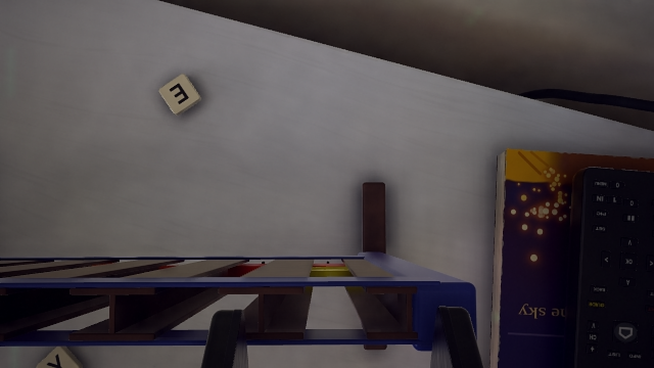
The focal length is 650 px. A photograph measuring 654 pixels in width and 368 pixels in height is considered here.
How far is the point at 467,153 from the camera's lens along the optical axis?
0.404m

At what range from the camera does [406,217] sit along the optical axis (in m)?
0.400

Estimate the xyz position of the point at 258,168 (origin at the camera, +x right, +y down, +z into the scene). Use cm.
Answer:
(-4.3, -1.0, 40.2)

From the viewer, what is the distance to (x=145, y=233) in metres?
0.398

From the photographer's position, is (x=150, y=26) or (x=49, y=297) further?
(x=150, y=26)

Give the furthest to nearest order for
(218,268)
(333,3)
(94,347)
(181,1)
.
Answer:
(181,1), (333,3), (94,347), (218,268)

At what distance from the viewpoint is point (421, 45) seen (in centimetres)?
51.2

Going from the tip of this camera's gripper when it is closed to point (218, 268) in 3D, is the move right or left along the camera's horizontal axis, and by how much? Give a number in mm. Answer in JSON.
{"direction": "left", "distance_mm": 44}

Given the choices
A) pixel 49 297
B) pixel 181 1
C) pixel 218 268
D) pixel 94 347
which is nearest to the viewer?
pixel 49 297

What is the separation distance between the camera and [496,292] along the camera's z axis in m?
0.383

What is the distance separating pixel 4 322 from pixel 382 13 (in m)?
0.360

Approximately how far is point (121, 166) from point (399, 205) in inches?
6.82

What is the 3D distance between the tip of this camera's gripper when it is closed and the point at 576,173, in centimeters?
25.7

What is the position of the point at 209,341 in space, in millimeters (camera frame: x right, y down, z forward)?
(-23, 31, 128)

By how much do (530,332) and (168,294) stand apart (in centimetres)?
23.7

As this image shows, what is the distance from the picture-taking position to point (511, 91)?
0.564m

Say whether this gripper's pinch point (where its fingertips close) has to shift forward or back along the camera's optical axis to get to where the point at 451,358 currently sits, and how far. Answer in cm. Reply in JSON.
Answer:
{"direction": "back", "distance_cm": 2.2}

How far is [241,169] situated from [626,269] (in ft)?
0.741

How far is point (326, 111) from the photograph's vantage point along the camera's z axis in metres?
0.405

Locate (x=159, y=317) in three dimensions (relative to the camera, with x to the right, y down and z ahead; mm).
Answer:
(-46, 37, 180)

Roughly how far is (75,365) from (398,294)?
285 mm

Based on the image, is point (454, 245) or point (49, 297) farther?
point (454, 245)

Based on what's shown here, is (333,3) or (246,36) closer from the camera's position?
(246,36)

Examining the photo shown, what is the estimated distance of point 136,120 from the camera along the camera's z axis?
1.325 ft

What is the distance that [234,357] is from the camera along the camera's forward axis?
12.5cm

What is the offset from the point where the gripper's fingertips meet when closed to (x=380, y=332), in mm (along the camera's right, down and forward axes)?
(10, 1, 6)

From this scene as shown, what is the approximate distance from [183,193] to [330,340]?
267mm
